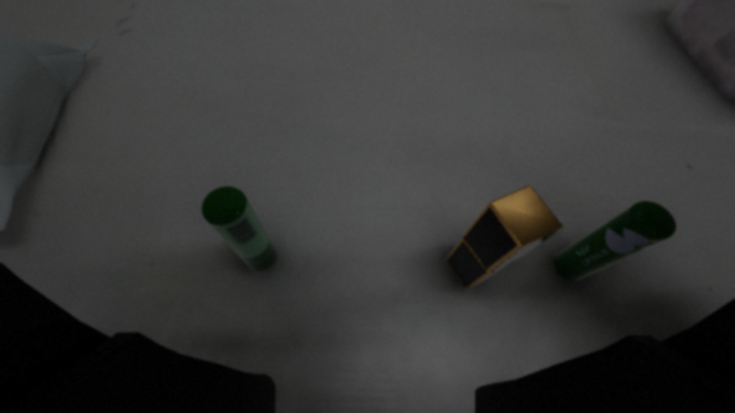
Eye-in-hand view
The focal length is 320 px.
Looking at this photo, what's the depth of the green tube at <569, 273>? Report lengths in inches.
7.7in
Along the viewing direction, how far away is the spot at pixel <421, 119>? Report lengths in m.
0.259m
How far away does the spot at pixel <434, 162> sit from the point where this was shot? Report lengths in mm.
240mm
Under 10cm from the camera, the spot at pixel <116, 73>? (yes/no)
No
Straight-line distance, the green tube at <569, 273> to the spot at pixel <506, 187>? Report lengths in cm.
6.9cm
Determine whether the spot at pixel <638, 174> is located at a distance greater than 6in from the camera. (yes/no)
Yes
